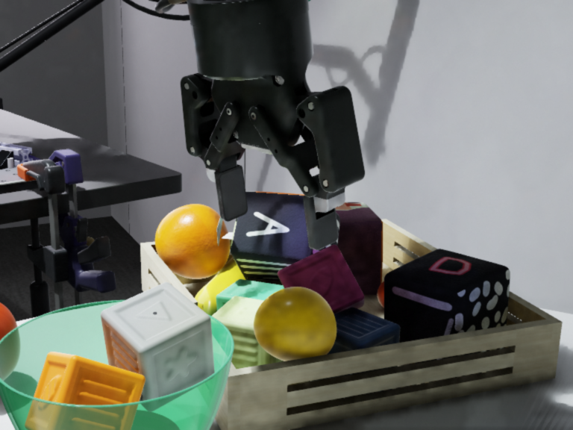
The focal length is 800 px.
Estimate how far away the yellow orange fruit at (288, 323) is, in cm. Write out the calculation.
True size ≈ 5.9 cm
Edges: (253, 329), (334, 316)
Apparent size = √((334 − 253)² + (329 − 316)²) = 82 px
Distance = focal length × true size / apparent size = 800 × 5.9 / 82 = 57.6 cm
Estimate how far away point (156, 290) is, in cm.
54.3
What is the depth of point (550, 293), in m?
1.18
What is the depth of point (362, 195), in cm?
162.8
